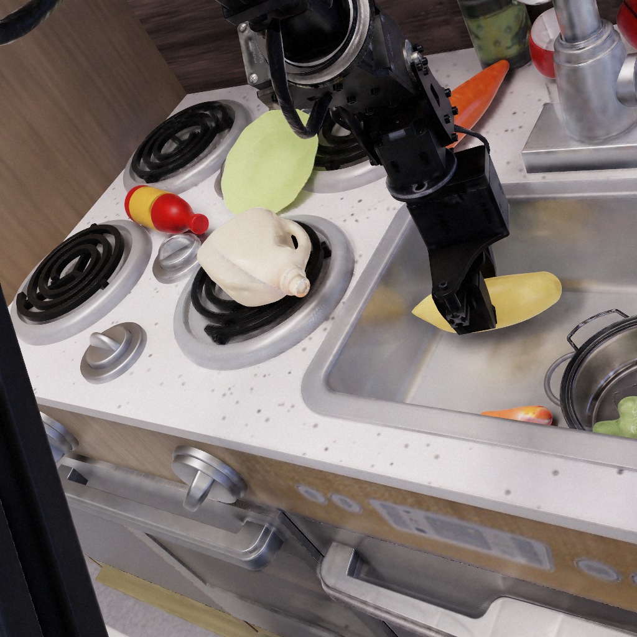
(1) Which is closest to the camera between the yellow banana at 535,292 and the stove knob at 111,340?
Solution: Pretty sure it's the yellow banana.
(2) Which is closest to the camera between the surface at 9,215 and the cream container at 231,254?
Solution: Pretty sure it's the cream container at 231,254.
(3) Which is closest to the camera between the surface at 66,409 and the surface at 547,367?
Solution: Pretty sure it's the surface at 547,367.
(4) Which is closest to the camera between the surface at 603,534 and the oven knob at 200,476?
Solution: Pretty sure it's the surface at 603,534.
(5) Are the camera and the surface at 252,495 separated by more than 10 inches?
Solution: Yes.
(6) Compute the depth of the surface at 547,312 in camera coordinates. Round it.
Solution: Its depth is about 20 inches.
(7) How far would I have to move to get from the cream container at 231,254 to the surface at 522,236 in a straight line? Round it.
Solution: ~7 inches
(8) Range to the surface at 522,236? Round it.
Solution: Maybe 20 inches.
